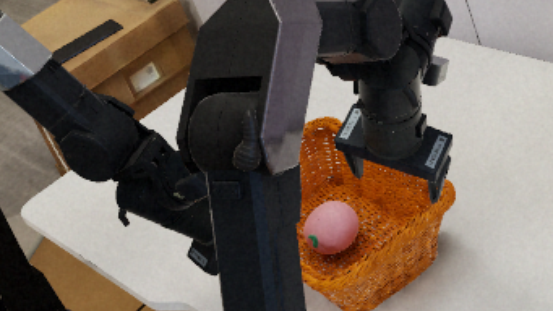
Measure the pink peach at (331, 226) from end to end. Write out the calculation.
True size ≈ 6.5 cm
Edge pixels: (311, 247), (351, 207)
Apparent size = √((351 - 311)² + (247 - 207)²) = 57 px
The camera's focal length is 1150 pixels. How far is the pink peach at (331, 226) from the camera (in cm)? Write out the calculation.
Depth = focal length × true size / apparent size = 1150 × 6.5 / 57 = 131.1 cm
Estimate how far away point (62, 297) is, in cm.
280.2
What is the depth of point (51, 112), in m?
1.14
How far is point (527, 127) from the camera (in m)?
1.45
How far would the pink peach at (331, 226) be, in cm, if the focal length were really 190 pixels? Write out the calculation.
Depth = focal length × true size / apparent size = 190 × 6.5 / 57 = 21.7 cm
